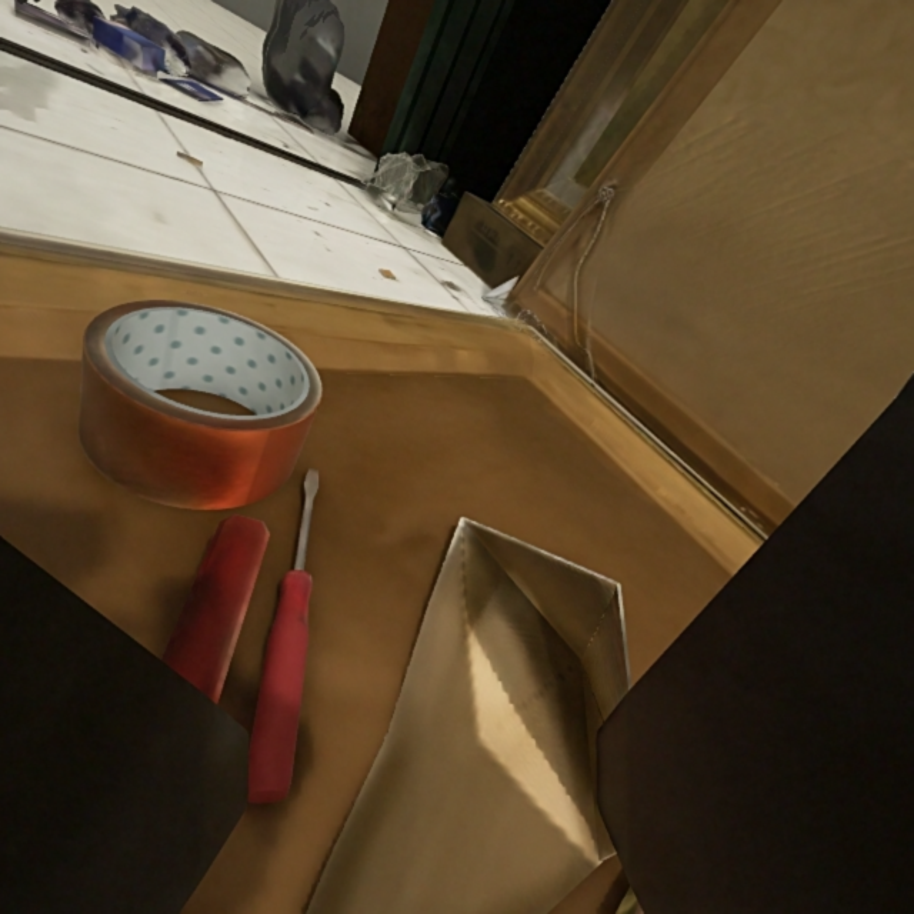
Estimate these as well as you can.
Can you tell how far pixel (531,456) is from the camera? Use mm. It's 417 millimeters away.
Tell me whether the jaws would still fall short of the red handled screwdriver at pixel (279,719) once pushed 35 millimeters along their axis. yes
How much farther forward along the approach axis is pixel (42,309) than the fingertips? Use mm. 177 millimeters from the fingertips.
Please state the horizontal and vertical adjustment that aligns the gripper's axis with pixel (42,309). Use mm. 218 millimeters left and 134 millimeters up.
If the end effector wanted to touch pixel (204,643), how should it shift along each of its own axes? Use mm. The fingertips will meet pixel (204,643) after a gripper-frame move of 81 millimeters left, 13 millimeters down and 88 millimeters forward.
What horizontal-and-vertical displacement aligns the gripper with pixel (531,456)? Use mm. Needs 71 millimeters right and 60 millimeters up to point at pixel (531,456).
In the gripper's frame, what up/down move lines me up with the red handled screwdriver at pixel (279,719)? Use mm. In the tool frame, the vertical correction needed to align with the red handled screwdriver at pixel (279,719) is 38 millimeters down.
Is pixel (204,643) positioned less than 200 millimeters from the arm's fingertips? yes
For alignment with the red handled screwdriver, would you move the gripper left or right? Easy: left.
